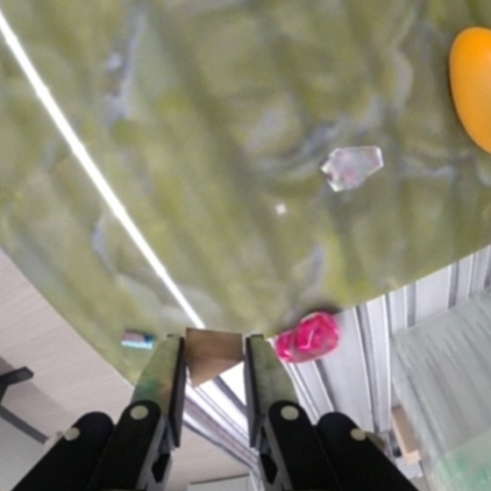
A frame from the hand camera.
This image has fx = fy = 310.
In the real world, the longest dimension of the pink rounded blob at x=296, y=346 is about 4.3 cm.
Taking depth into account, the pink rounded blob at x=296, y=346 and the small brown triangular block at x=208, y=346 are 10.0 cm apart.
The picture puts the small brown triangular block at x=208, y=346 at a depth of 10.6 cm.
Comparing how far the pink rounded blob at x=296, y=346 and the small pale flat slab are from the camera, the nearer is the small pale flat slab.
